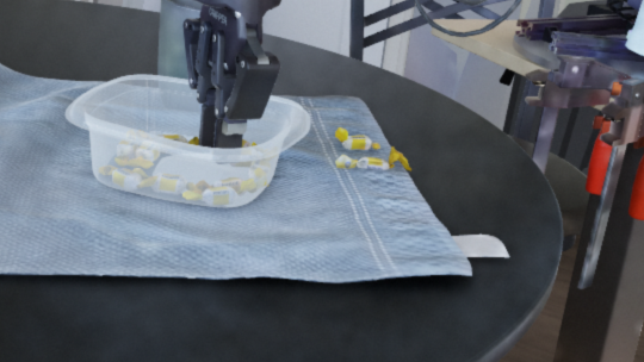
Input: How far apart, point to point, are the clear lunch box at pixel (192, 164) and the sweet at pixel (376, 163)? [meters] Roughly is fine.
Output: 0.19m
Input: Between the clear lunch box at pixel (192, 164) and the sweet at pixel (376, 163), which is at greater depth?
Output: The sweet
Input: The surface at (169, 359) is less than 0.7m from camera, true? Write 1 for yes and 0 for no.
Output: 1
Input: At what distance from the camera does the surface at (64, 76) appear? [meters] Roughly is fine.
Output: 1.01m
Input: dist the surface at (487, 305) to the surface at (146, 287)? [meters] Roughly is fine.
Output: 0.22m
